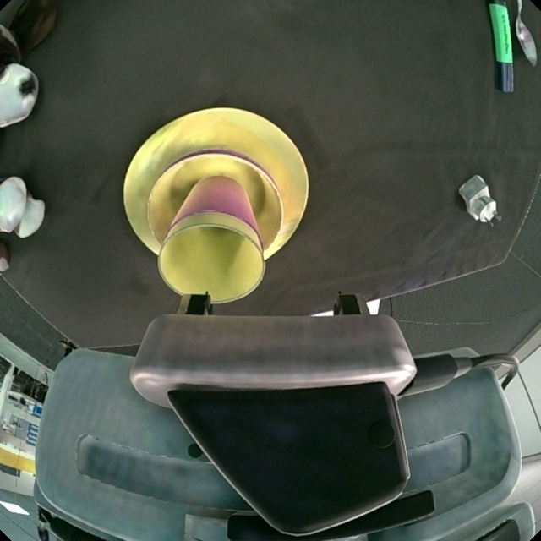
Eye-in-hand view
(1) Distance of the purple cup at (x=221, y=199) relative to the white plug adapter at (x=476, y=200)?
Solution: 12.7 inches
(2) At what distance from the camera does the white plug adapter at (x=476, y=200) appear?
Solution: 10.2 inches
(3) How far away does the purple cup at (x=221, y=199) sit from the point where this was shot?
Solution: 7.0 inches
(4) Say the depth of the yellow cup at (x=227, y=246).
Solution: 9.4 inches
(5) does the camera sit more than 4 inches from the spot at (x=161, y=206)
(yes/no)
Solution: yes
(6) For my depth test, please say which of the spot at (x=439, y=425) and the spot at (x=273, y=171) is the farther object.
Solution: the spot at (x=273, y=171)
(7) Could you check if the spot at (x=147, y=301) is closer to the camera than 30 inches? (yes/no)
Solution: yes
